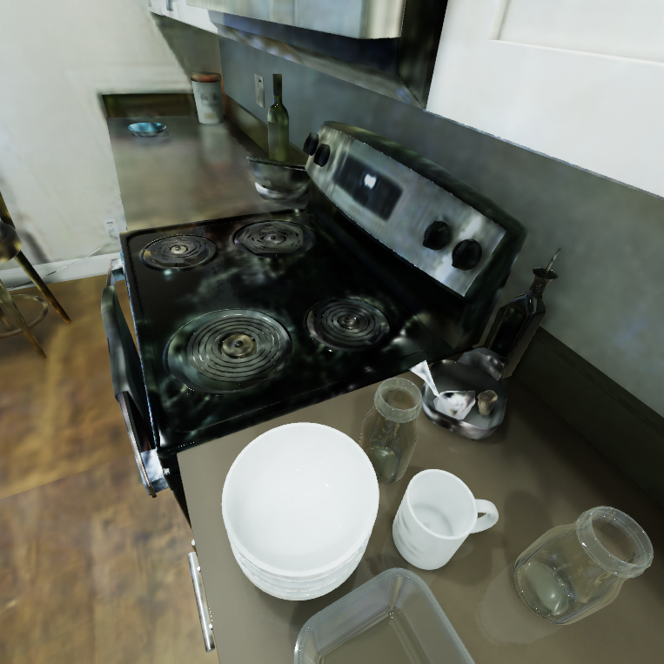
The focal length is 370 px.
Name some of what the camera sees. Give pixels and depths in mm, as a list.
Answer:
- clear glass bottle (570, 593): 371 mm
- metal cooking vessel (293, 182): 1222 mm
- range knob (438, 230): 691 mm
- white mug (438, 526): 494 mm

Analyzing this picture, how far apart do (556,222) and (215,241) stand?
0.822m

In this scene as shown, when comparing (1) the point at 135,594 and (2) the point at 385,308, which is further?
(1) the point at 135,594

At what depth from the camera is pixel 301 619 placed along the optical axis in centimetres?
41.6

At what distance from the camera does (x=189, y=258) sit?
37.71 inches

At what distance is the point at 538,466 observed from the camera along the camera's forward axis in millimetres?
580

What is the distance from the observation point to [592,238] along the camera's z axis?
21.87 inches

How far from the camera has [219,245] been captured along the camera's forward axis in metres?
1.026

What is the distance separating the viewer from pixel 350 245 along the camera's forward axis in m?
1.055

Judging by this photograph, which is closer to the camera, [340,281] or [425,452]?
[425,452]

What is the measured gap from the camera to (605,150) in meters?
0.228

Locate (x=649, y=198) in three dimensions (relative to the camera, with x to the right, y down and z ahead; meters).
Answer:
(0.410, -0.172, 0.481)

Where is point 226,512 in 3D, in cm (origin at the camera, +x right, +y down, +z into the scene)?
(-10.5, 18.0, 37.2)

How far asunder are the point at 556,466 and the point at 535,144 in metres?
0.509

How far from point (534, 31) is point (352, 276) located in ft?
2.318

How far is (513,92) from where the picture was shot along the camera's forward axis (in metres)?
0.270

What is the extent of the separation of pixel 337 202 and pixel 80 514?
1.403 m

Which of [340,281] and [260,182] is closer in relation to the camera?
[340,281]
